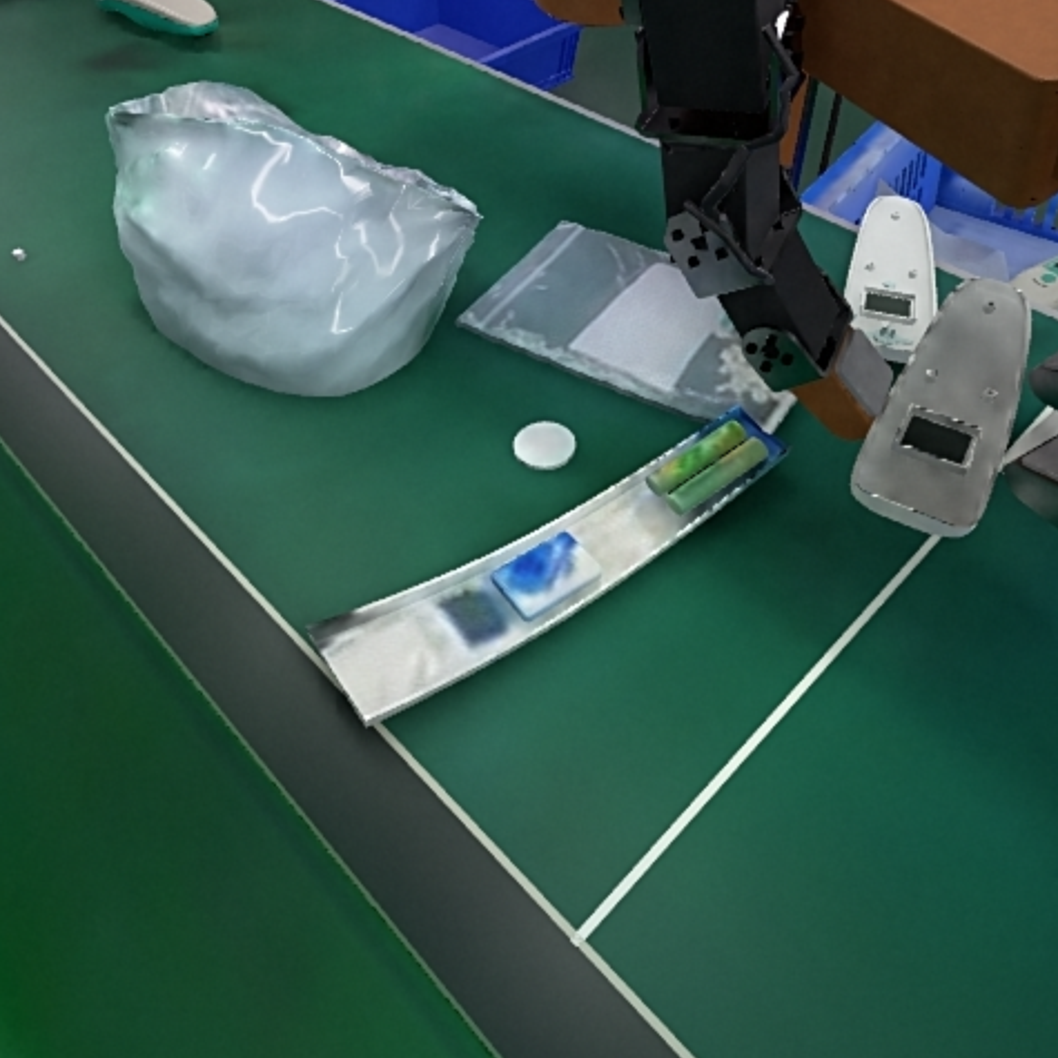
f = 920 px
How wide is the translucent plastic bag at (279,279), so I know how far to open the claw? approx. 15.9 cm
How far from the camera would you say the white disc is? approx. 38.3 cm
